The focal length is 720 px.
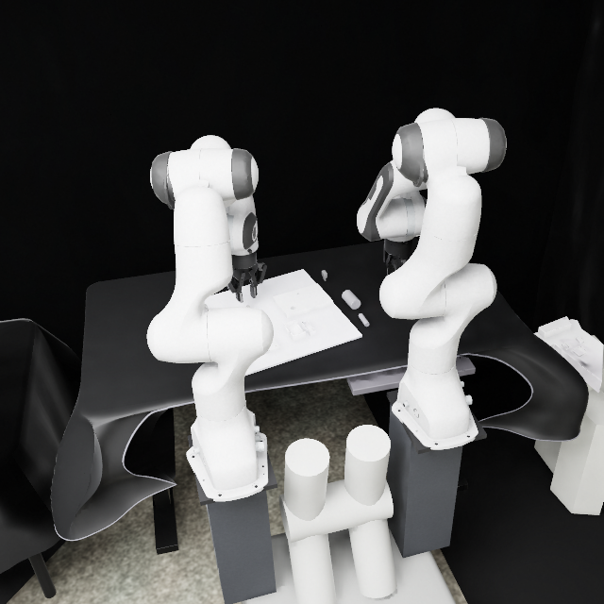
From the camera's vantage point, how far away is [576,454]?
2265 mm

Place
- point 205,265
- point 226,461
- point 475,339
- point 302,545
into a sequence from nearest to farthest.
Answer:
point 205,265
point 226,461
point 302,545
point 475,339

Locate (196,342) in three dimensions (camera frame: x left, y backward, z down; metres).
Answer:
(0.208, -1.415, 0.079)

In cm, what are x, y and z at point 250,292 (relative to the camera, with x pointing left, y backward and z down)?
(15.0, -208.5, -2.9)

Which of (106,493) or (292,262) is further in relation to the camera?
(292,262)

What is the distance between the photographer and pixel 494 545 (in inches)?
89.82

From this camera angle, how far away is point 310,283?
220.2 centimetres

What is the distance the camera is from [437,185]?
1.357 m

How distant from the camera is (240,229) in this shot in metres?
1.802

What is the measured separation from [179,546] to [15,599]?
512 millimetres

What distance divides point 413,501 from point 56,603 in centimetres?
116.0

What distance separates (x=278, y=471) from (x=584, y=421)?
1.051m

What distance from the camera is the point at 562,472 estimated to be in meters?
2.363

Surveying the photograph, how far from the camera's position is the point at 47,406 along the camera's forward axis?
6.835 feet

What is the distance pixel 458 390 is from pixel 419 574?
1.989 feet

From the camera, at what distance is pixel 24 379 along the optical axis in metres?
1.957

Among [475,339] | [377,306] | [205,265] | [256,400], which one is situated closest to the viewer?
[205,265]

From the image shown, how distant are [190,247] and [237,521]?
717 millimetres

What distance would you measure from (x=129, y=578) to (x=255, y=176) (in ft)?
4.742

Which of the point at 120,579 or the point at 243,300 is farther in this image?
the point at 120,579

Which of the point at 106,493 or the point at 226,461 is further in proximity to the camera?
the point at 106,493

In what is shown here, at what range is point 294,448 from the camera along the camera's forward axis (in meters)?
1.678

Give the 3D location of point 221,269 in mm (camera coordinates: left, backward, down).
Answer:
(157, -1393, -63)
